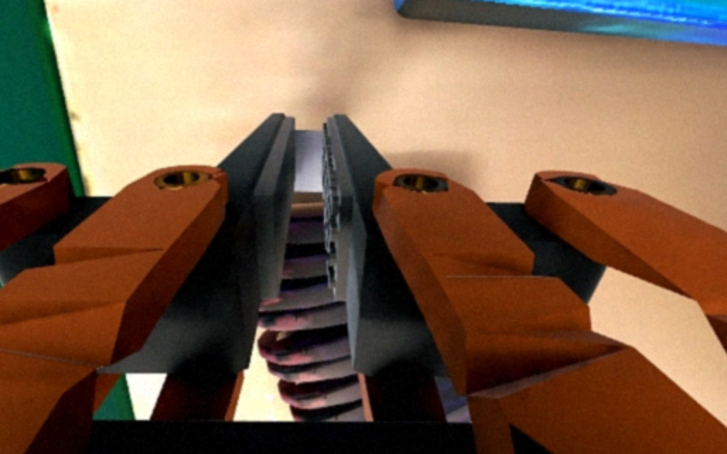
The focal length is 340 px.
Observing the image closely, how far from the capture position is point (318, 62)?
0.128 meters

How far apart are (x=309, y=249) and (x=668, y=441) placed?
4.44 inches

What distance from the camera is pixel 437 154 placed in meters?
0.146

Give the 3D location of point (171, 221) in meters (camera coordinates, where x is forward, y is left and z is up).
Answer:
(0.027, 0.017, 0.001)

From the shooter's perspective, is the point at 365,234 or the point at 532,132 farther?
the point at 532,132

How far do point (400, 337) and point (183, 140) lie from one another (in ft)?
0.410

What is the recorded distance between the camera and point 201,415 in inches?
1.54

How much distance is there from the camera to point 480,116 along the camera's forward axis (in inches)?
5.68

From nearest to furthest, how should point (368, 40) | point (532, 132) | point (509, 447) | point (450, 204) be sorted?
1. point (509, 447)
2. point (450, 204)
3. point (368, 40)
4. point (532, 132)

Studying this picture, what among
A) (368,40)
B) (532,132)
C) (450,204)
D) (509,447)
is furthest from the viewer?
(532,132)

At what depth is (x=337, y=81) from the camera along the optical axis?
0.131m

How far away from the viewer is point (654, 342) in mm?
190

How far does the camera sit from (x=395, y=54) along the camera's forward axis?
0.433ft

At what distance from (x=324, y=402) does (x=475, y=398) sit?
0.454ft

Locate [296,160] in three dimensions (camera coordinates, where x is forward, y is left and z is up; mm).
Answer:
(107, 23, 22)

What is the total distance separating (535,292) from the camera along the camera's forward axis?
0.077 ft

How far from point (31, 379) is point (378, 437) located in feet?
0.057

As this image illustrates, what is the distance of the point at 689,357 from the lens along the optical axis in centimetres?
19.6

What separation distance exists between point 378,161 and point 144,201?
0.134ft

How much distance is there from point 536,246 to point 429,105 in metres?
0.112

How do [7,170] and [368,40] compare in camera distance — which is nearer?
[7,170]

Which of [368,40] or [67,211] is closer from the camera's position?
[67,211]

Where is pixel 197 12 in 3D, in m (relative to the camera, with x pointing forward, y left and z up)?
(0.116, 0.063, 0.080)
